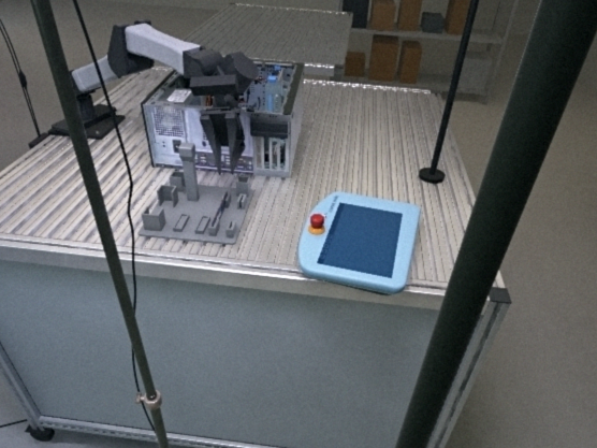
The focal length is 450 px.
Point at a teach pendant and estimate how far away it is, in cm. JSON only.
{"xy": [374, 234], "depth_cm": 93.2}
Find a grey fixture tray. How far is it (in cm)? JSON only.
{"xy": [190, 216], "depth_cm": 101.7}
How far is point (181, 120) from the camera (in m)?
1.11
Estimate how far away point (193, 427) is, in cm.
130.3
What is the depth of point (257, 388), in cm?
115.1
